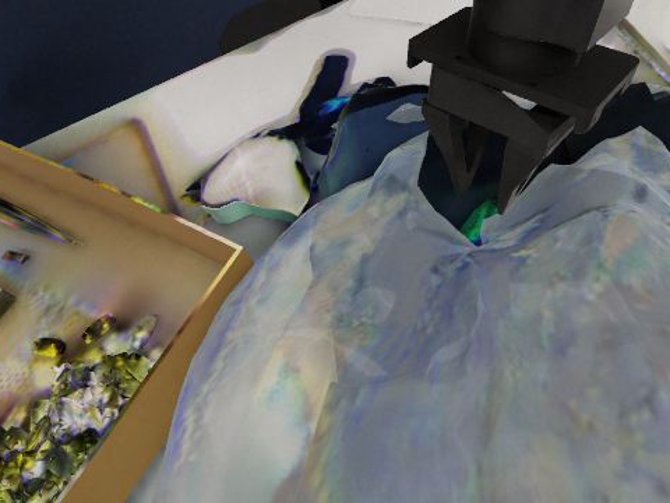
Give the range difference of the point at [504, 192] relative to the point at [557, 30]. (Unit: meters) 0.081 m
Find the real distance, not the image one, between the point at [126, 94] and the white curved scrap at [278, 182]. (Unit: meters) 1.377 m
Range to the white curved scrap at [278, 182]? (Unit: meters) 0.397 m
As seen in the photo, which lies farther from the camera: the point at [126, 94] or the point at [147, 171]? the point at [126, 94]
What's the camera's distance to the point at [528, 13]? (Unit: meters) 0.205 m
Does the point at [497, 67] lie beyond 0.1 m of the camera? yes
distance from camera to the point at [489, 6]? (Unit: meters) 0.214 m
